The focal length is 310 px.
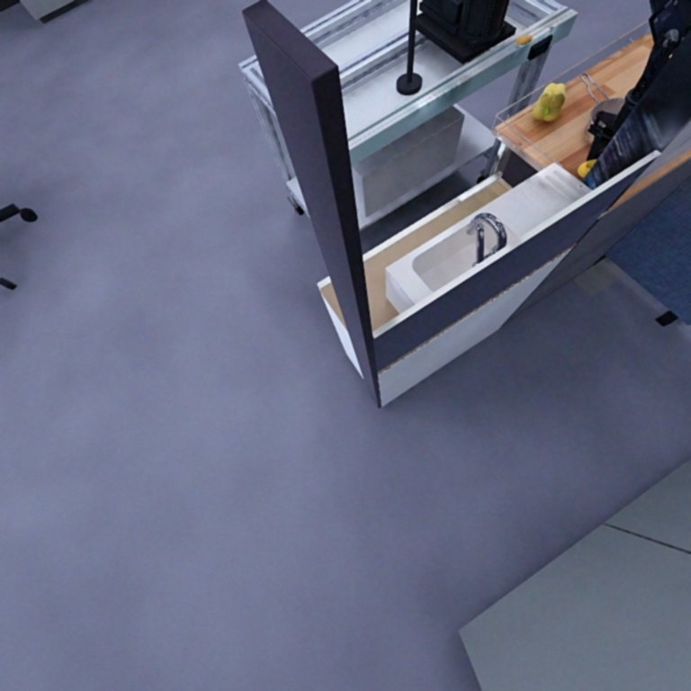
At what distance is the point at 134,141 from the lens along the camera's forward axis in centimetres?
155.7

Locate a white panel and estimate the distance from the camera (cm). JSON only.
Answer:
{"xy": [406, 230], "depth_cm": 65.3}

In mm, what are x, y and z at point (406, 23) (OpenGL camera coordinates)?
(158, 839, -809)

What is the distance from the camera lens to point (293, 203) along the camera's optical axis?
118.6 cm

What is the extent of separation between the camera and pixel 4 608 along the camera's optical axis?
0.937 metres

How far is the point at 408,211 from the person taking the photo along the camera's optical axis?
1211 millimetres

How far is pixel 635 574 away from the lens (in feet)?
1.920

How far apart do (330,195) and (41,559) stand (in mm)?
1445

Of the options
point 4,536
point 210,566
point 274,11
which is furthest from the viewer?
point 4,536

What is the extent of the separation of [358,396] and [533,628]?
0.648m

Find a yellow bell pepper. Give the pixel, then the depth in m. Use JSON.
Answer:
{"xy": [542, 112], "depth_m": 0.582}

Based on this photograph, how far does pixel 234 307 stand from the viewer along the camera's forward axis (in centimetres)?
117.3

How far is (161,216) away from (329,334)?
96.7 centimetres

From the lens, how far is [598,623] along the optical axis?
1.777 ft

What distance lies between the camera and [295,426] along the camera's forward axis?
1001 millimetres

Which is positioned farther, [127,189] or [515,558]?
[127,189]

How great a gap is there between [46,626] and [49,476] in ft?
1.396

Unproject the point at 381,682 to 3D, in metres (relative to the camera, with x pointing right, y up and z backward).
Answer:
(0.091, -0.838, -0.772)

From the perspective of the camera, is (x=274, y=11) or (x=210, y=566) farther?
(x=210, y=566)
